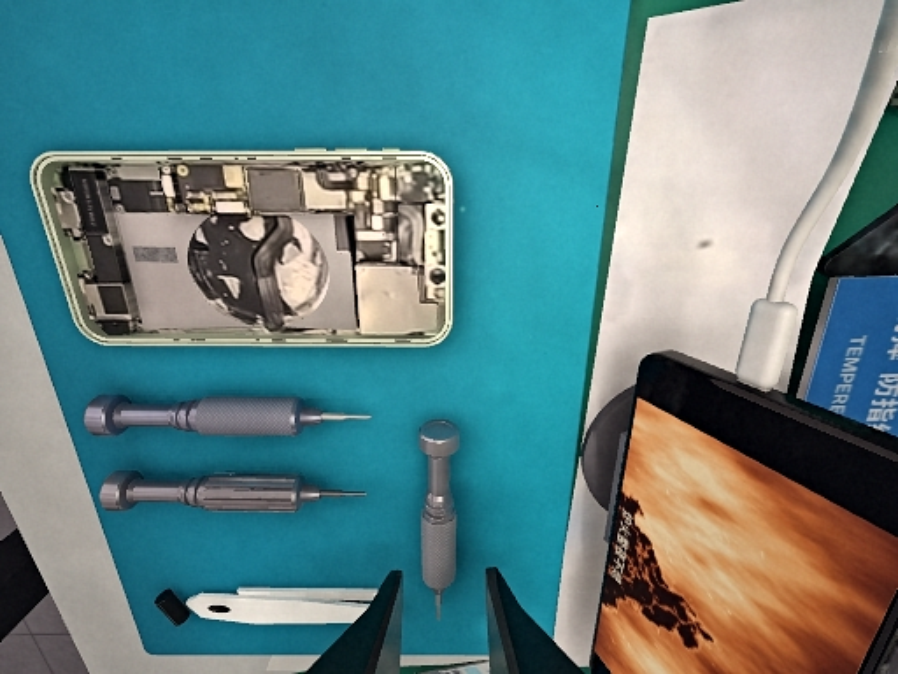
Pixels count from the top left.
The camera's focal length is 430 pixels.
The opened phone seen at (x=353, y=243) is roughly 7.1 cm across.
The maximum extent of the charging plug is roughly 2.4 cm.
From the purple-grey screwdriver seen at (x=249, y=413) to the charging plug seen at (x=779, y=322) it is 17.8 cm.
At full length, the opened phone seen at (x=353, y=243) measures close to 14.9 cm.
